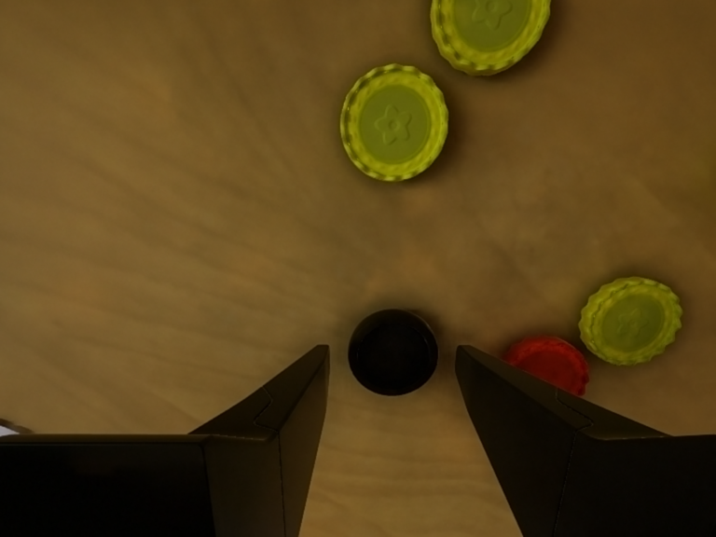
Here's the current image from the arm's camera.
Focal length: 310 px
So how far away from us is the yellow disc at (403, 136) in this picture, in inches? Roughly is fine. Approx. 4 inches
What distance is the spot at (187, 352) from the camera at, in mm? Approx. 117 millimetres
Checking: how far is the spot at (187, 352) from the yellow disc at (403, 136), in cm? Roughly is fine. Approx. 11 centimetres
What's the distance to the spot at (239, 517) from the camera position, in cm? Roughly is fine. Approx. 4 centimetres
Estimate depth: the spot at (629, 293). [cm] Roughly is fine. Approx. 11 centimetres
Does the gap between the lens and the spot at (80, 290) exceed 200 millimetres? No
